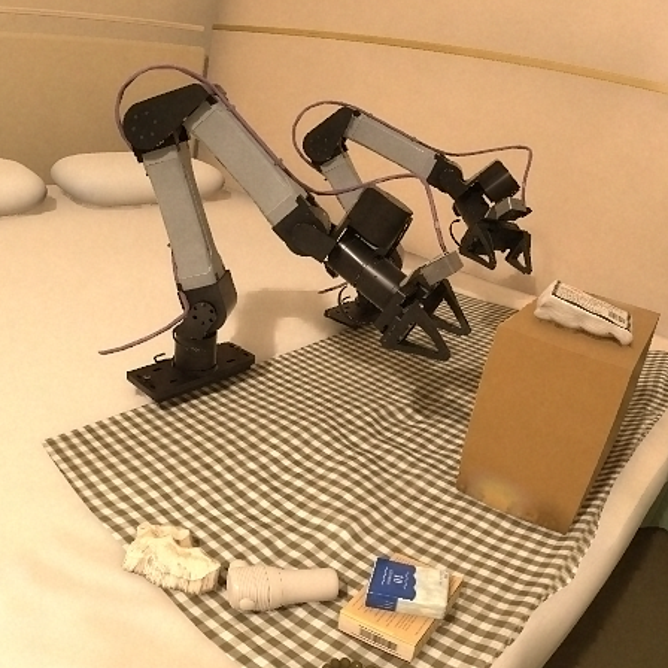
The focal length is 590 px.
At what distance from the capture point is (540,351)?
0.620 metres

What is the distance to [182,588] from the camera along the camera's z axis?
52.1 centimetres

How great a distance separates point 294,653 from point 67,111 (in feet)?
6.565

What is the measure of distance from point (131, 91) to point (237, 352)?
157.6 centimetres

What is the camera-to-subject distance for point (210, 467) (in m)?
0.720

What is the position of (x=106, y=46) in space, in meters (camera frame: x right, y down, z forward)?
(-0.849, -1.022, 1.877)

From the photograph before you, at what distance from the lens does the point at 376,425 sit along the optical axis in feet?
2.846

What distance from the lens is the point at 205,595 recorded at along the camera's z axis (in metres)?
0.529

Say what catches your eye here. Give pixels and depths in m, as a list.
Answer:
- white wipes pack [586, 315]: 0.631 m
- brown bead bracelet [334, 665]: 0.458 m
- brown cardboard box [528, 407]: 0.644 m
- tan medicine carton [401, 628]: 0.484 m
- blue-white pocket tissue pack [394, 582]: 0.514 m
- off-white ribbed cylinder [316, 585]: 0.528 m

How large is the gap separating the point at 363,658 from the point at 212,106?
637 mm

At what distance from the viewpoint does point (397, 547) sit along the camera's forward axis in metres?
0.633

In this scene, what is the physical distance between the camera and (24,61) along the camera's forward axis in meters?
1.687

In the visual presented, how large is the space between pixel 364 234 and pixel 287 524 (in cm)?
36.9

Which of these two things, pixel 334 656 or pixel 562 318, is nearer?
pixel 334 656

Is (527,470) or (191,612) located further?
(527,470)

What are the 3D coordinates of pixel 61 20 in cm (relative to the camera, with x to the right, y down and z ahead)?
(-99.7, -108.8, 175.6)

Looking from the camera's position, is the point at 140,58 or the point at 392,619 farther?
the point at 140,58

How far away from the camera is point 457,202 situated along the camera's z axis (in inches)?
43.27
